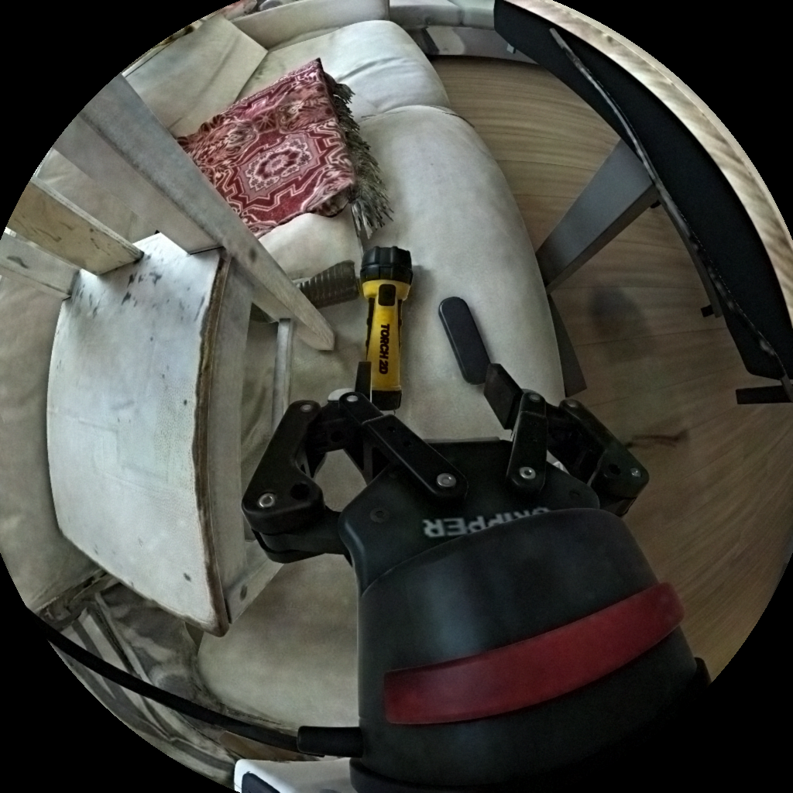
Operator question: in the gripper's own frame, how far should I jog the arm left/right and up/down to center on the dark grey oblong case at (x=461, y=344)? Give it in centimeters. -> Right by 6.8cm, then down by 4.5cm.
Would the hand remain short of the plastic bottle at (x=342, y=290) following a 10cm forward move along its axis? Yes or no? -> Yes.
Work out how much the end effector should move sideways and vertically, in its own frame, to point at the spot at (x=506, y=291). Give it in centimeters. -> Right by 14.0cm, then up by 1.3cm.
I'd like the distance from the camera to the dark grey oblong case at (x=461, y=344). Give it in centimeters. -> 33.5cm.
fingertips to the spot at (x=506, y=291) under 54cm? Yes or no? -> Yes.
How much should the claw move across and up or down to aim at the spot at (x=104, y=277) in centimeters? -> Left by 27.3cm, then up by 8.8cm.
